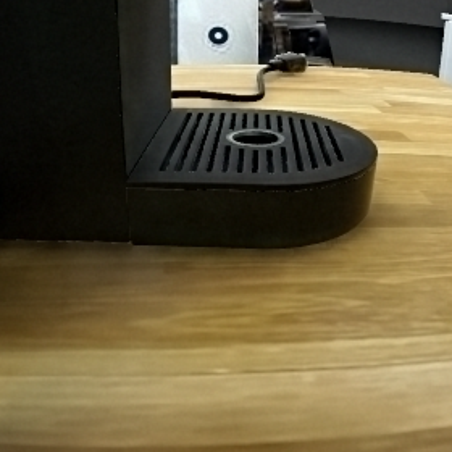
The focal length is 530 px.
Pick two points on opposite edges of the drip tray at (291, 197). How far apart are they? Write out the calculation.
Real size ≈ 10.6 cm
Edges: (129, 178), (374, 178)
Apparent size = 374 - 129 = 245 px
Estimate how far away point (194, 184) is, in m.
0.202
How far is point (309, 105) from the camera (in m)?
0.438
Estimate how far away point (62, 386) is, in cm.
14.7
